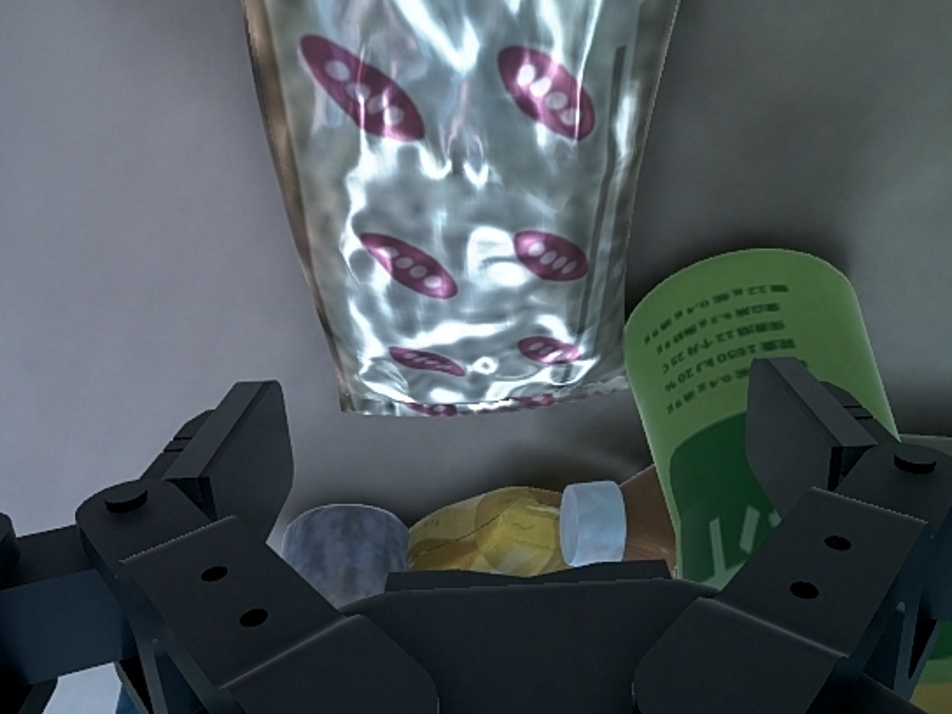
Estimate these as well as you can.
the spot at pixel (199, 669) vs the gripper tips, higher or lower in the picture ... lower
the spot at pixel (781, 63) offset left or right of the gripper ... right 5.8 cm
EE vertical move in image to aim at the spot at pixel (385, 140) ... up
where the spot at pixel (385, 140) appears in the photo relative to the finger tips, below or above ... above
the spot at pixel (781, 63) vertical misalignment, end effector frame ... up 6.1 cm
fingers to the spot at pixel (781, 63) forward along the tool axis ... 4.1 cm
